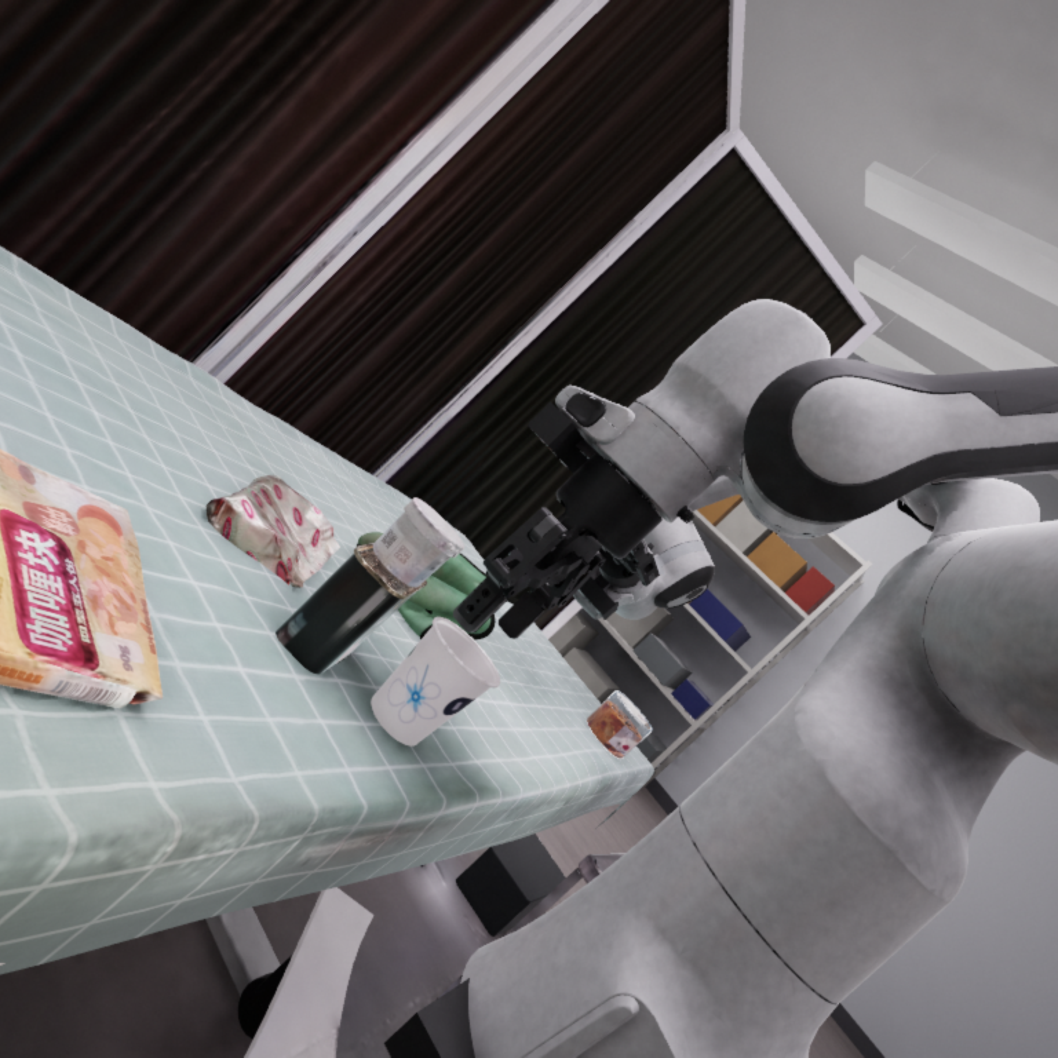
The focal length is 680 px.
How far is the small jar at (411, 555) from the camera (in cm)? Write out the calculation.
Actual size ~ 4.7 cm
Opposite edges: (386, 530), (431, 575)
Apparent size = sqrt((431 - 386)**2 + (575 - 530)**2) = 64 px
Depth = focal length * actual size / apparent size = 680 * 4.7 / 64 = 49.9 cm
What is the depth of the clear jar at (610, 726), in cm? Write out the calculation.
Actual size ~ 8.0 cm
Opposite edges: (595, 709), (631, 750)
Apparent size = sqrt((631 - 595)**2 + (750 - 709)**2) = 55 px
Depth = focal length * actual size / apparent size = 680 * 8.0 / 55 = 98.9 cm
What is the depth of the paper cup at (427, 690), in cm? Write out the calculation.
Actual size ~ 10.1 cm
Opposite edges: (387, 732), (476, 642)
Apparent size = sqrt((476 - 387)**2 + (732 - 642)**2) = 127 px
Depth = focal length * actual size / apparent size = 680 * 10.1 / 127 = 54.1 cm
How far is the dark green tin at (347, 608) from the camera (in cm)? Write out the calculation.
Actual size ~ 8.5 cm
Opposite edges: (297, 659), (380, 577)
Apparent size = sqrt((380 - 297)**2 + (659 - 577)**2) = 117 px
Depth = focal length * actual size / apparent size = 680 * 8.5 / 117 = 49.4 cm
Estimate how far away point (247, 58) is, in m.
0.790
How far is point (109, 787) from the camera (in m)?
0.287
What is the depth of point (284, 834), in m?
0.366
